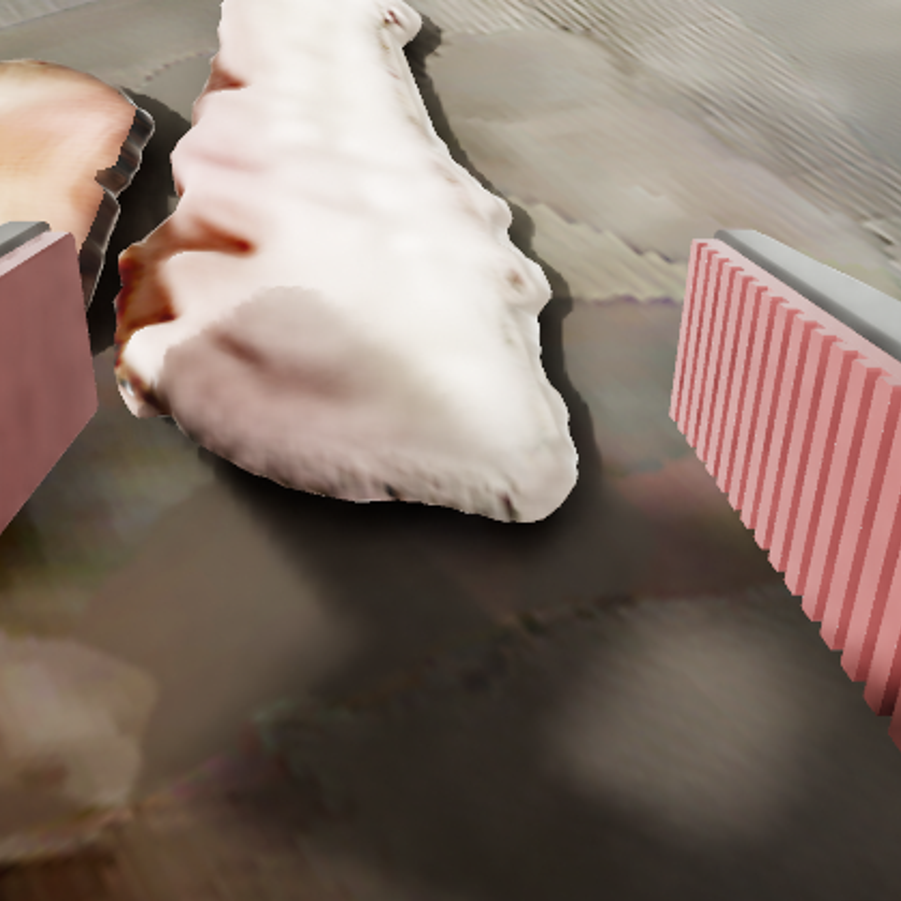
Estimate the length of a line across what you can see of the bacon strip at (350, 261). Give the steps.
True size ≈ 6.1 cm
Endpoints: (118, 261), (532, 261)
Size in the image = 532 − 118 = 414 px
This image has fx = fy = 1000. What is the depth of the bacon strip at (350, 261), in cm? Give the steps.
Distance = focal length × true size / size in the image = 1000 × 6.1 / 414 = 14.7 cm
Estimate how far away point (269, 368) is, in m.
0.134
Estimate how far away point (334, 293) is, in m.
0.142
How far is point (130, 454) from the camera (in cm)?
13.4
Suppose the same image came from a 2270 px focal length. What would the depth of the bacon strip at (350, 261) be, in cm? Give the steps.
Distance = focal length × true size / size in the image = 2270 × 6.1 / 414 = 33.4 cm
